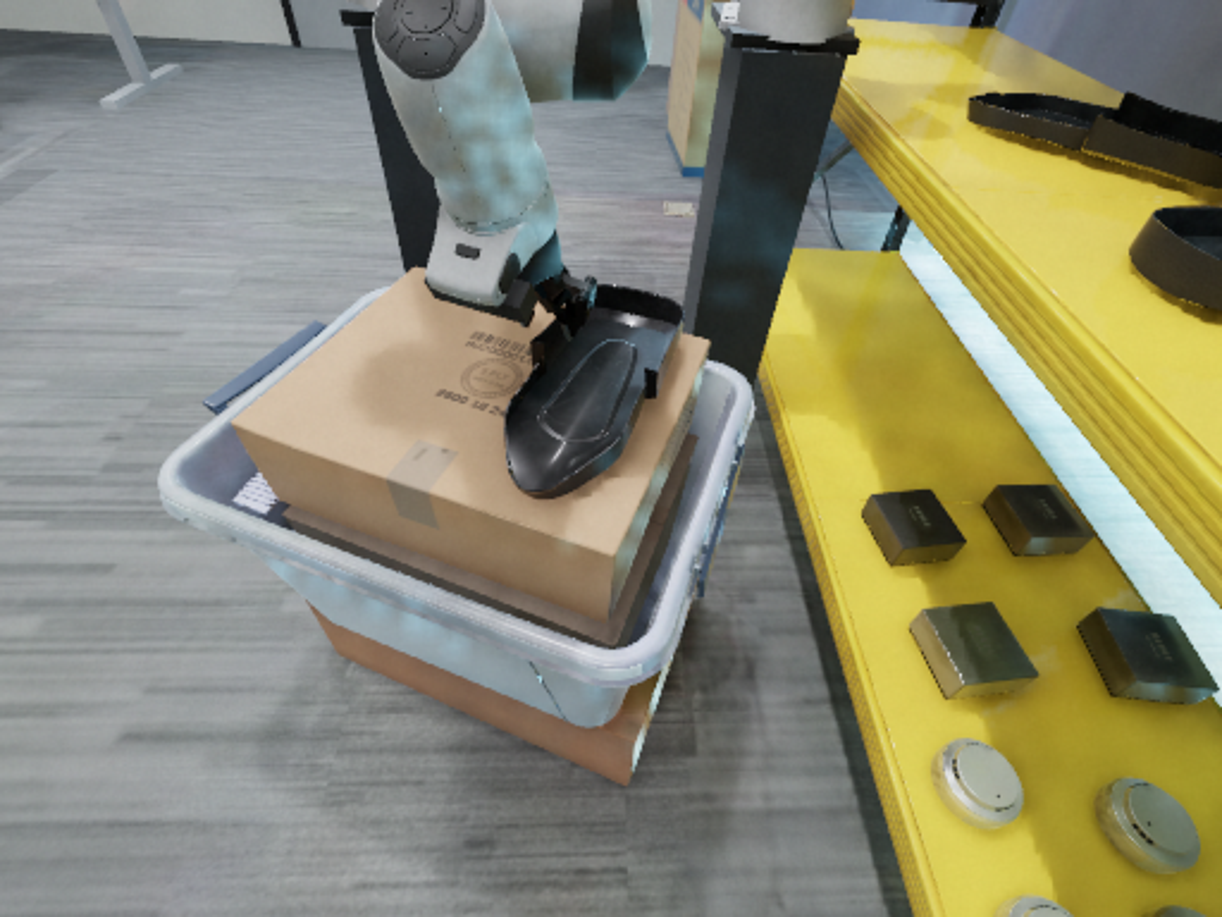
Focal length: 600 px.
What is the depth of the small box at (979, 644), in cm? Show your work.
Real span ≈ 12.3 cm
Edge pixels: (928, 670), (1009, 630)
Apparent span = √((1009 − 928)² + (670 − 630)²) = 90 px
Depth = focal length × real span / apparent span = 600 × 12.3 / 90 = 82.0 cm
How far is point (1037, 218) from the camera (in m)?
0.62
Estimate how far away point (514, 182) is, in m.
0.44
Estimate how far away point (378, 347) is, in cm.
71.2
